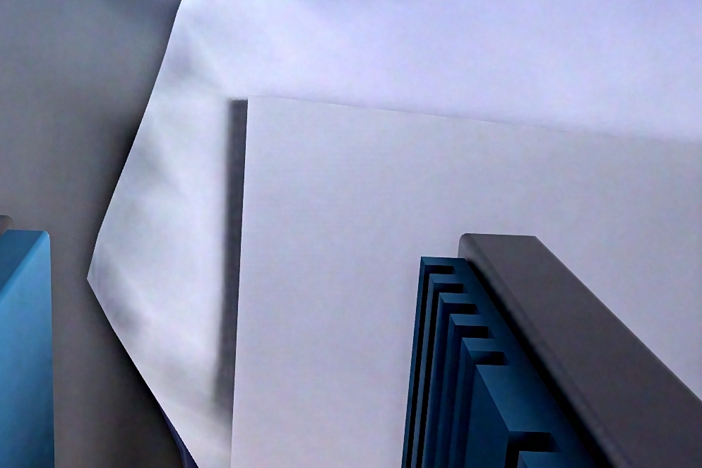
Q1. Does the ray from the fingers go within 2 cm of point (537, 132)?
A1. no

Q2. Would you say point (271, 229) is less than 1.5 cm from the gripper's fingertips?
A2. no

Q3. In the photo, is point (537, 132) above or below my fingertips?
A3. above

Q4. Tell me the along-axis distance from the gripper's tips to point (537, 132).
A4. 4.0 cm

